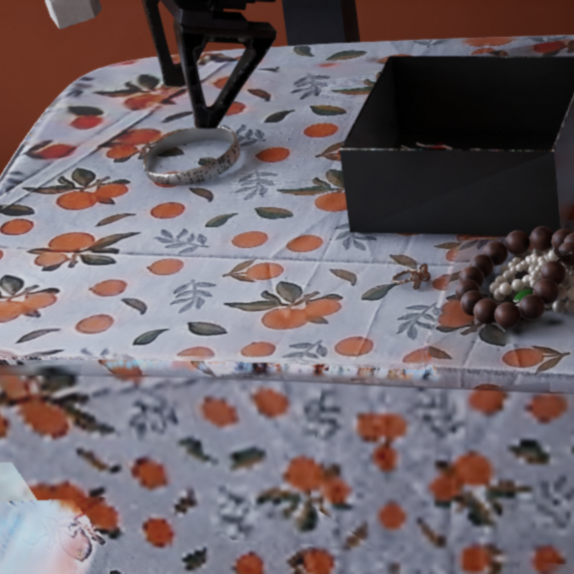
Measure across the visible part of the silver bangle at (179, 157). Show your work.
Real size ≈ 6.6 cm
Edge pixels: (142, 165), (240, 146)
Size in the image = sqrt((240 - 142)^2 + (165 - 146)^2) = 100 px
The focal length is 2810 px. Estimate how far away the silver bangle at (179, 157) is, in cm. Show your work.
Depth = focal length * real size / size in the image = 2810 * 6.6 / 100 = 185.5 cm
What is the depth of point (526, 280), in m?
1.613
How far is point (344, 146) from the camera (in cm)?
169.1
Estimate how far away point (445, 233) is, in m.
1.695
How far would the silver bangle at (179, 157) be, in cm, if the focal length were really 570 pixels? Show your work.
Depth = focal length * real size / size in the image = 570 * 6.6 / 100 = 37.6 cm
